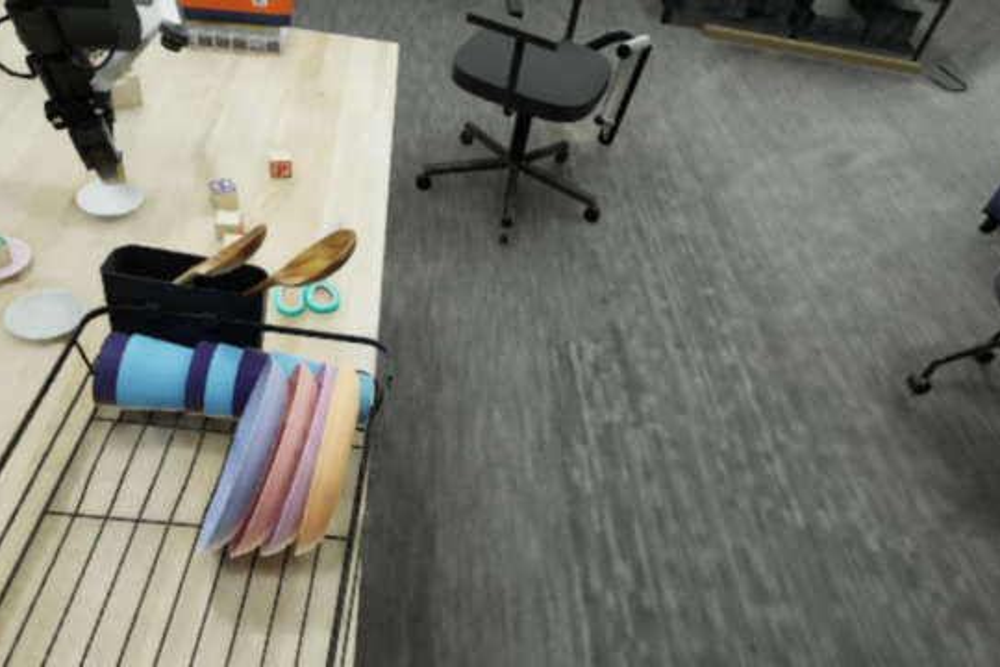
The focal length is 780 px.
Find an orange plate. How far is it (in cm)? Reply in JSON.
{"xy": [326, 480], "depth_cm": 60.9}
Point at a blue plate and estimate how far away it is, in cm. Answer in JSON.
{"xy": [273, 402], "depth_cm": 62.4}
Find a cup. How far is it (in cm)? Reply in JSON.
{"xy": [108, 399], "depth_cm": 73.7}
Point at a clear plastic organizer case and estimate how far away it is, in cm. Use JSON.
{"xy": [265, 37], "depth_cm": 136.8}
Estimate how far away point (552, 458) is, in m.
1.944
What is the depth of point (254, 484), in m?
0.609
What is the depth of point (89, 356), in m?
0.842
